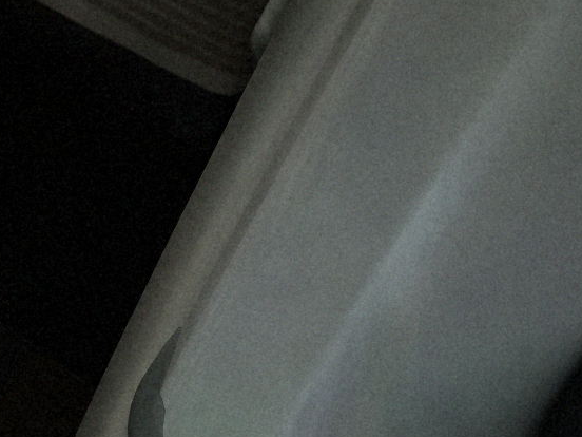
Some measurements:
### Which object lies further away from the lens, the spot at x=112, y=1 or the spot at x=180, y=254? Reply in plain English.
In this photo, of the spot at x=112, y=1 and the spot at x=180, y=254, the more distant one is the spot at x=112, y=1.

### is the spot at x=146, y=260 more distant from the lens than the spot at x=296, y=141
Answer yes or no.
yes

### Find the distance between the spot at x=267, y=339 and the camera. Reply in plain English.
The distance from the camera to the spot at x=267, y=339 comes out to 18.2 cm.

### Need depth of the spot at x=447, y=341 from the camera. Reply in plain English.
The camera sees the spot at x=447, y=341 at a depth of 18.9 cm.

### Has the spot at x=247, y=420 got more than 12 cm of space between it and the camera? Answer yes or no.
yes

